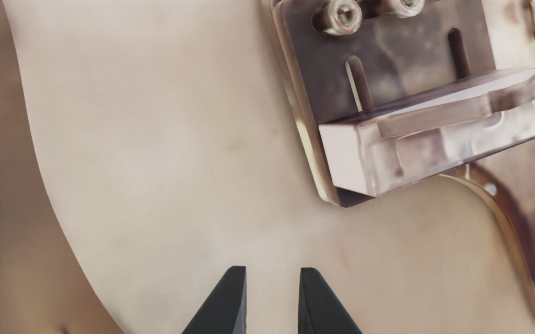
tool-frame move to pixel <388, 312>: Right 0.031 meters, down 0.037 meters, forward 0.032 meters.
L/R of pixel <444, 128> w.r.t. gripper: Right.
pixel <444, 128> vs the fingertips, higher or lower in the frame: Higher.
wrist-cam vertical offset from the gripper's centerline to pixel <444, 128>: Up 0.024 meters.
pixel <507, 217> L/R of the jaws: Right.
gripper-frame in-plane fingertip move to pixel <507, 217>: Right 0.064 meters, down 0.016 meters.
